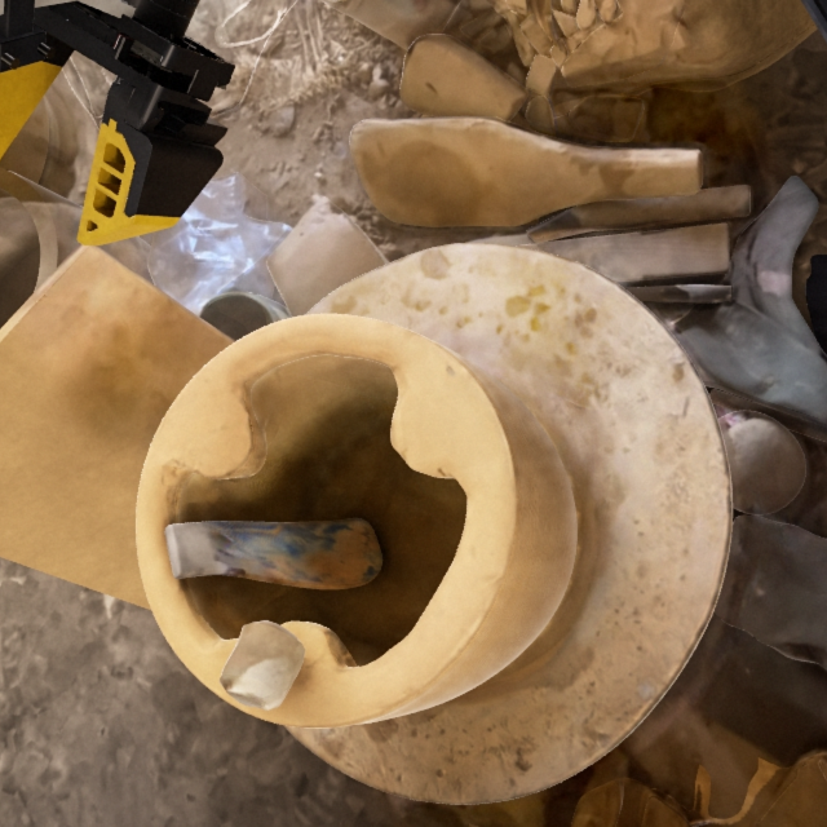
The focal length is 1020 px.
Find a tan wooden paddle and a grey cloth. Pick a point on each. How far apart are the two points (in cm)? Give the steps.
Tan wooden paddle: at (472, 173), depth ≈ 102.7 cm
Grey cloth: at (743, 340), depth ≈ 95.6 cm
Offset across the image ≈ 30.9 cm
Depth offset = 102.7 - 95.6 = 7.1 cm
Straight-line distance = √(offset across the image² + depth offset²) = √(30.9² + 7.1²) = 31.7 cm
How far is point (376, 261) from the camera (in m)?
1.049
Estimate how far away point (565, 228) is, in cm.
102.6
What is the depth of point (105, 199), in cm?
44.0
